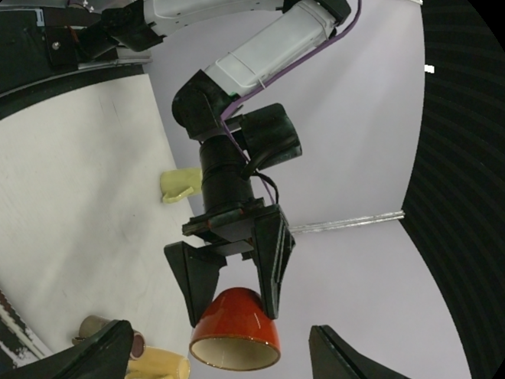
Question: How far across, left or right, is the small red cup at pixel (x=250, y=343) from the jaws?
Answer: Right 2.0 cm

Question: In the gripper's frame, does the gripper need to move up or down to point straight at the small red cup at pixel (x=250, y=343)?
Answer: Down

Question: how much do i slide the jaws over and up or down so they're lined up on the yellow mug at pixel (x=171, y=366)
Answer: Left 10.3 cm and down 20.4 cm

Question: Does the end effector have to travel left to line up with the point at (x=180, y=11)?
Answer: Yes

